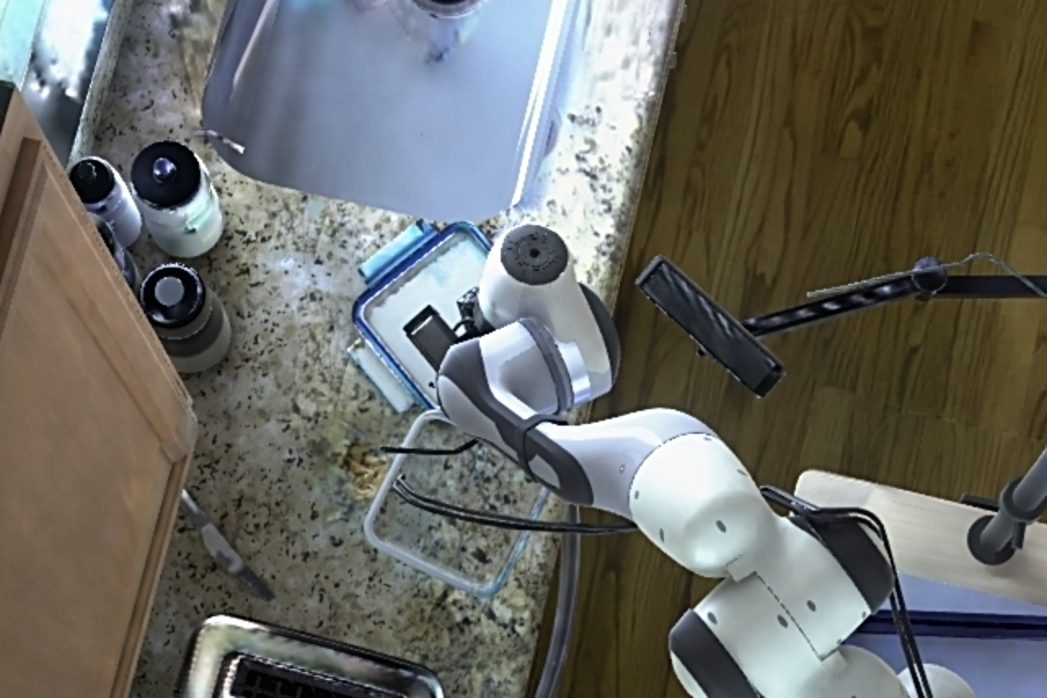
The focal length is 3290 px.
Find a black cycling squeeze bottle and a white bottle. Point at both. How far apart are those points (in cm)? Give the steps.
Black cycling squeeze bottle: pixel (201, 336), depth ≈ 349.6 cm
White bottle: pixel (201, 222), depth ≈ 354.7 cm
Difference in the image plane ≈ 11.9 cm
Depth difference = 354.7 - 349.6 = 5.1 cm
Distance = √(difference in the image plane² + depth difference²) = √(11.9² + 5.1²) = 12.9 cm
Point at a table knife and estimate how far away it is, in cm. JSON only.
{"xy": [229, 558], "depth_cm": 354.5}
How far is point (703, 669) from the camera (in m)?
2.920
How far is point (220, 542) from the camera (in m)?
3.549
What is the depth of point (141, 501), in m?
2.894
